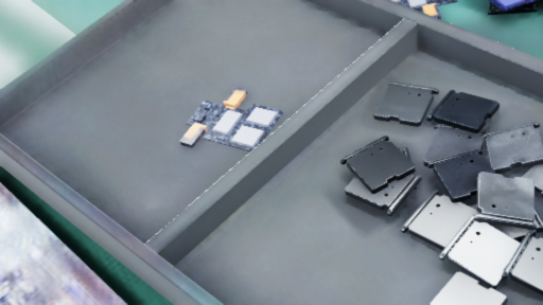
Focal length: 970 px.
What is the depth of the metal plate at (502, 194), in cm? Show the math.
Actual span ≈ 3.8 cm
Edge pixels: (477, 196), (534, 204)
Span in pixels = √((534 − 477)² + (204 − 196)²) = 58 px
Depth = focal length × actual span ÷ span in pixels = 970 × 3.8 ÷ 58 = 63.6 cm
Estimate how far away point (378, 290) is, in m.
0.63
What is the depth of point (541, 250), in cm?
61.4
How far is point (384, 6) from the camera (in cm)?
79.7
